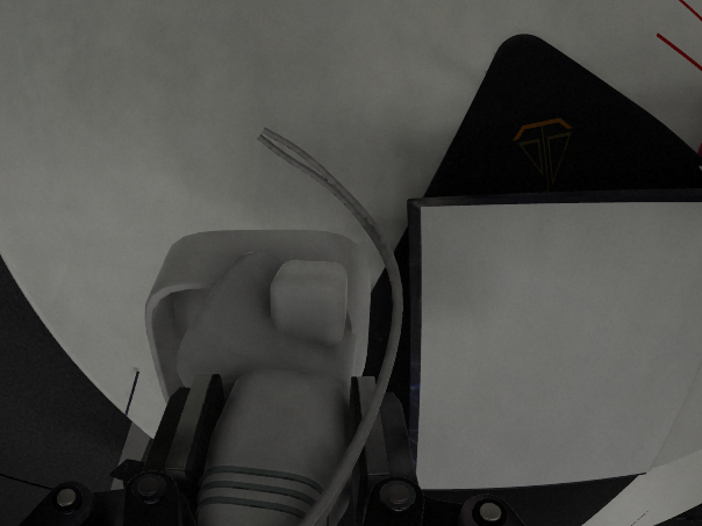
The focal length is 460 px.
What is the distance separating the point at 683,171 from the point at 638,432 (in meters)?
0.185

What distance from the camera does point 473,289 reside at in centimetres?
24.2

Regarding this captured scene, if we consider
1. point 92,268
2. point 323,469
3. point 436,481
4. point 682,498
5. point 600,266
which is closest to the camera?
point 323,469

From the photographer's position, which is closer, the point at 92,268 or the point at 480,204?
the point at 480,204

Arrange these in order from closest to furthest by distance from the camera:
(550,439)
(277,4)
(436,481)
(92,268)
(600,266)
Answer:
(277,4)
(600,266)
(92,268)
(550,439)
(436,481)

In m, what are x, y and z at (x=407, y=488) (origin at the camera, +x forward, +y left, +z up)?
(0.089, -0.012, -0.047)

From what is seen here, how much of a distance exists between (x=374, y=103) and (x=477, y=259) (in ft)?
0.313

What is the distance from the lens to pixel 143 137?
0.229 meters

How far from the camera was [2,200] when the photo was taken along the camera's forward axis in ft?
0.788

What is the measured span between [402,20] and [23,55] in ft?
0.701

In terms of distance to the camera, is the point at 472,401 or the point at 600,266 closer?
the point at 600,266

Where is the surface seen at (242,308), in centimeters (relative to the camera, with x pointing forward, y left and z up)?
(14.5, 3.5, -1.5)

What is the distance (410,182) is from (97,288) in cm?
20.9

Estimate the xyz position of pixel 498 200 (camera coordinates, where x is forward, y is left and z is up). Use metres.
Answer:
(0.218, -0.072, 0.030)

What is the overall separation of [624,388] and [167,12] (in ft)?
1.149

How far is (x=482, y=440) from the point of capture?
29.6 centimetres

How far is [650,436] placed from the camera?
0.922 ft

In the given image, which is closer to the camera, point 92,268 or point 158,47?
point 158,47

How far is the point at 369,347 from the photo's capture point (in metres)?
0.295

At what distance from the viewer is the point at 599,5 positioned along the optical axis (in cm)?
20.3

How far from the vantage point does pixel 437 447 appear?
304 millimetres

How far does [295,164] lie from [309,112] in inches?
3.01

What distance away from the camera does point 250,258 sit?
15.8cm
